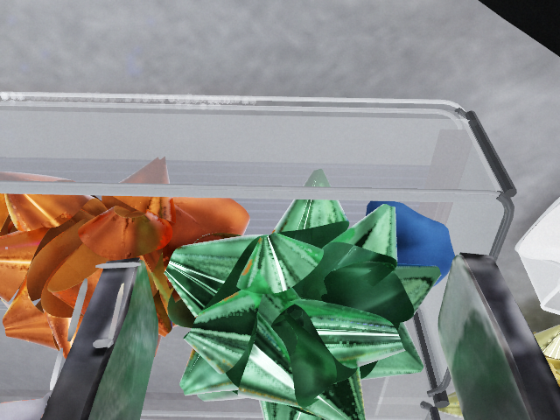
Along the camera's viewing axis, the surface at [133, 236] is eleven centimetres out.
The TCP must translate sideways to align with the surface at [481, 65], by four centimetres to the right.
The distance from the fingertips to the clear tray @ [143, 160] is four centimetres.
Aligning the TCP with the surface at [172, 211] requires a shift to the left.
The lateral correction needed for the surface at [133, 236] is to the left.
Along the gripper's pointing direction, the green bow @ [306, 303] lies ahead of the fingertips by one centimetre.
